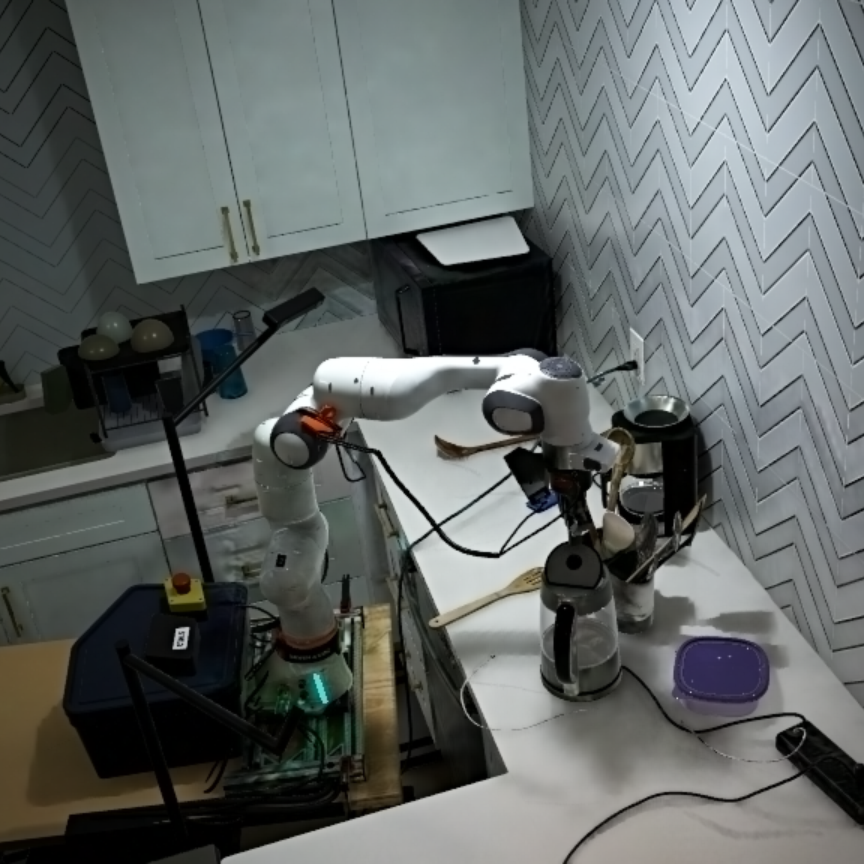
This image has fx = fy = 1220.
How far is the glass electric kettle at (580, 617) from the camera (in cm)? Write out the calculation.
Physical size ≈ 13.8 cm
Edge pixels: (540, 620), (616, 615)
Size in the image = √((616 − 540)² + (620 − 615)²) = 76 px
Distance = focal length × physical size ÷ size in the image = 1220 × 13.8 ÷ 76 = 221.5 cm
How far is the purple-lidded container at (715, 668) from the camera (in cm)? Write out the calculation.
Physical size ≈ 16.9 cm
Edge pixels: (673, 666), (769, 672)
Size in the image = √((769 − 673)² + (672 − 666)²) = 96 px
Distance = focal length × physical size ÷ size in the image = 1220 × 16.9 ÷ 96 = 214.8 cm
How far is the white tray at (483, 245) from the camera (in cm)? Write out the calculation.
Physical size ≈ 25.8 cm
Edge pixels: (432, 254), (523, 236)
Size in the image = √((523 − 432)² + (254 − 236)²) = 93 px
Distance = focal length × physical size ÷ size in the image = 1220 × 25.8 ÷ 93 = 338.5 cm
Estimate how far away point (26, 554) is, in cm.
320.6
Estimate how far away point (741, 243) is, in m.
2.23
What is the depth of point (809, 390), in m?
2.10
